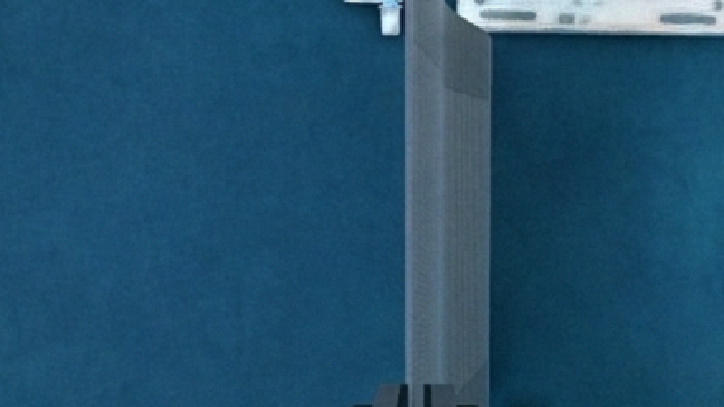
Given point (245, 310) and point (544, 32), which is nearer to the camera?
point (544, 32)

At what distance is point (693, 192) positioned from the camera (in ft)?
1.883

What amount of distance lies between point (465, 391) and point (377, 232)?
168mm

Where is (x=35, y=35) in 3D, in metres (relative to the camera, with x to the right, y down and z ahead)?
(-0.272, -0.141, 0.626)

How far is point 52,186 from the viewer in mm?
634

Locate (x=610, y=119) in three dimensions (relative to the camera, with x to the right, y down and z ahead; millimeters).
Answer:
(208, -70, 578)

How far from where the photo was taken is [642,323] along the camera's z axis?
586mm

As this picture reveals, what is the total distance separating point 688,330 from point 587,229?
0.402ft

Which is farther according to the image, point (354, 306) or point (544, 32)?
point (354, 306)

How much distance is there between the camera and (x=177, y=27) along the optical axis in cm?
61.2

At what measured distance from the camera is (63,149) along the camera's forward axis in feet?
2.068

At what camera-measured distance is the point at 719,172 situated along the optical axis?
22.46 inches

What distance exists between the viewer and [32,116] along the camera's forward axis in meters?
0.631

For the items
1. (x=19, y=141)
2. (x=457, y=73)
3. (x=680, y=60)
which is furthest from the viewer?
(x=19, y=141)

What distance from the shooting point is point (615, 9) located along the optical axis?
55.6 cm

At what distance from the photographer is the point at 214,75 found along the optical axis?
2.007ft

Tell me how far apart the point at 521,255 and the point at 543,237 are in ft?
0.078

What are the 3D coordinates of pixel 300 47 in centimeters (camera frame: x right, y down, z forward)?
(-5.1, -13.1, 60.2)

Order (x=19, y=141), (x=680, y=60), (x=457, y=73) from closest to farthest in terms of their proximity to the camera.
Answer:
(x=457, y=73), (x=680, y=60), (x=19, y=141)

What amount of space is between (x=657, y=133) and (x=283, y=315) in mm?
352

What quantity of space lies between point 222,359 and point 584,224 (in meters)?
0.332

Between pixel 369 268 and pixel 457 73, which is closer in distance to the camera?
pixel 457 73

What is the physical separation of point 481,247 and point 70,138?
363 mm
